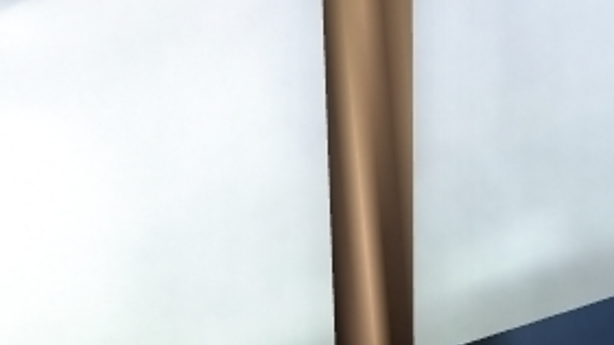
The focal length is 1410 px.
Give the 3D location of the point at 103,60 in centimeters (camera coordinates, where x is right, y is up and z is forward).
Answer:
(-2.8, 1.6, 20.1)

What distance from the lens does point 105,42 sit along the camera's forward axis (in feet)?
0.654

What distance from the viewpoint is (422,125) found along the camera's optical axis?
0.194 m

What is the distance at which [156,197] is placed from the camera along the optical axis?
210 mm

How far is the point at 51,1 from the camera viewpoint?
0.198 m

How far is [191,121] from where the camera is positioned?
20.2cm

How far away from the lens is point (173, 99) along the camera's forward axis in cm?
20.1

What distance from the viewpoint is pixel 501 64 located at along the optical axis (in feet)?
0.615

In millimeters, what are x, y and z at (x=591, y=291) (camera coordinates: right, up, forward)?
(41, -17, 201)

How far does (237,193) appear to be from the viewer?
20.7cm

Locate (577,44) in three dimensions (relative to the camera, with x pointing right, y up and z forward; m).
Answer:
(0.035, 0.017, 0.184)

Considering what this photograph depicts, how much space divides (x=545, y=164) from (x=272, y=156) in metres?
0.039

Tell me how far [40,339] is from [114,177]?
3.5cm

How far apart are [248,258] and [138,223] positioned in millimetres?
17

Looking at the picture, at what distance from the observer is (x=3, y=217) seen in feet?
0.715
